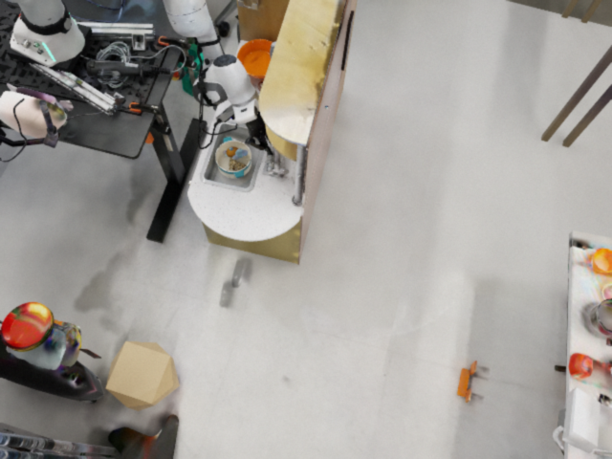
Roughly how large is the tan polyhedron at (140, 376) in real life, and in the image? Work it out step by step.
Actual size ≈ 22.9 cm
Edge pixels: (118, 400), (164, 351)
Apparent size = √((164 − 118)² + (400 − 351)²) = 67 px
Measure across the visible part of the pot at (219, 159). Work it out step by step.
Actual size ≈ 13.4 cm
Edge pixels: (226, 176), (240, 141)
Apparent size = √((240 − 226)² + (176 − 141)²) = 38 px
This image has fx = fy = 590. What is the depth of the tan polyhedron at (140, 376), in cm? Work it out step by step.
Depth = focal length × actual size ÷ apparent size = 590 × 22.9 ÷ 67 = 201.7 cm
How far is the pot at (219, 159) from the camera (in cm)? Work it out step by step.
Depth = focal length × actual size ÷ apparent size = 590 × 13.4 ÷ 38 = 208.1 cm
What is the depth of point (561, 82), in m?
2.89
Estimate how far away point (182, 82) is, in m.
2.79
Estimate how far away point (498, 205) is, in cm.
262.4
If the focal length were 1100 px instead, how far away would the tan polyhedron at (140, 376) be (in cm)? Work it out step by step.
Depth = focal length × actual size ÷ apparent size = 1100 × 22.9 ÷ 67 = 376.0 cm
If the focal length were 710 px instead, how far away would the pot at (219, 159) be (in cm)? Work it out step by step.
Depth = focal length × actual size ÷ apparent size = 710 × 13.4 ÷ 38 = 250.4 cm
